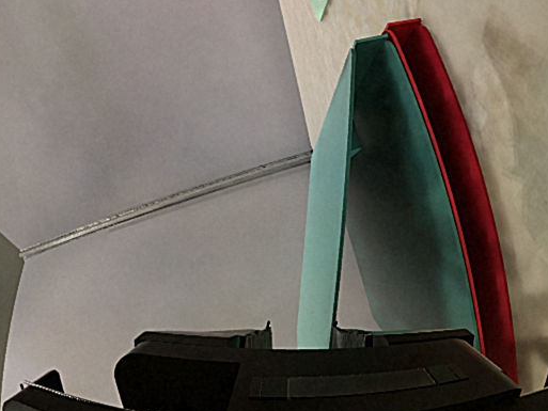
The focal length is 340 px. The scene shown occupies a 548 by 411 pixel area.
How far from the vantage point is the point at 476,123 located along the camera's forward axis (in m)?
0.12

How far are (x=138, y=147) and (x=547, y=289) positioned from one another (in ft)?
2.48

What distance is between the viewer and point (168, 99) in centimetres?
64.4

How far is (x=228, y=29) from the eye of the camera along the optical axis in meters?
0.56

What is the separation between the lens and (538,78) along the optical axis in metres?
0.07

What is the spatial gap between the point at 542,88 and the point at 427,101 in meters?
0.08

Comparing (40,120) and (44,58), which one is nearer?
(44,58)

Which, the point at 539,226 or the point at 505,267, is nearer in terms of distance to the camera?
the point at 539,226

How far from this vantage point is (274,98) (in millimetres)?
689

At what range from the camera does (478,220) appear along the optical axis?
0.441 feet

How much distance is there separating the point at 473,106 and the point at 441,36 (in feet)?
0.11

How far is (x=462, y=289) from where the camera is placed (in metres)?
0.13

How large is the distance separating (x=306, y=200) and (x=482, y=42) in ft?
2.09

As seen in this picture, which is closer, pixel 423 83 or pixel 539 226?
pixel 539 226

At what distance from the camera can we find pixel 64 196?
29.83 inches

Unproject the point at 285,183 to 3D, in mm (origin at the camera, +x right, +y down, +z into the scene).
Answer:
(27, -52, 778)

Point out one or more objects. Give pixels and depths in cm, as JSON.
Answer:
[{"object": "teal folder", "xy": [423, 264], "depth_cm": 17.1}, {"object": "red folder", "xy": [448, 148], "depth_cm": 14.5}]

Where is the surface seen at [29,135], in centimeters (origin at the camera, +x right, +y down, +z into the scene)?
(-55.6, -15.6, 61.6)
